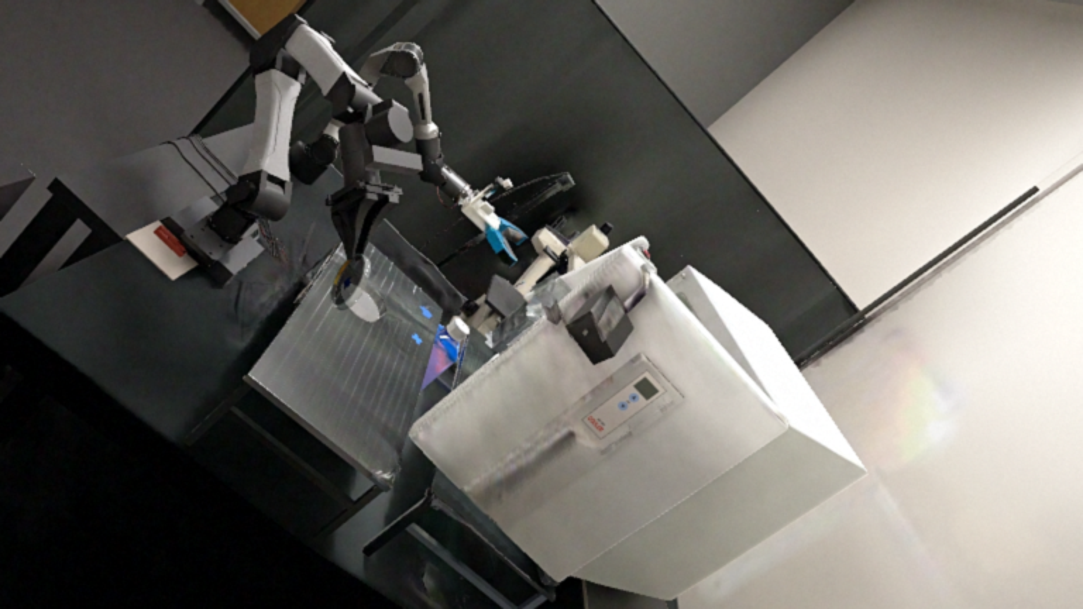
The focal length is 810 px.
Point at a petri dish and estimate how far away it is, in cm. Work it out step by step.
Position in the image: (344, 293)
Endpoints: (337, 308), (363, 255)
Apparent size = √((363 - 337)² + (308 - 255)²) = 59 px
True size ≈ 9.3 cm
Depth = focal length · true size / apparent size = 810 · 9.3 / 59 = 127.7 cm
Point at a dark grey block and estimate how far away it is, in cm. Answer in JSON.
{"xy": [591, 341], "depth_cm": 104.5}
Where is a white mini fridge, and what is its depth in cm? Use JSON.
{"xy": [592, 481], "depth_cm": 118.5}
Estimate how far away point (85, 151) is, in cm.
259.8
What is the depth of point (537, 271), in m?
2.077
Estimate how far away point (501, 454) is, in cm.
118.8
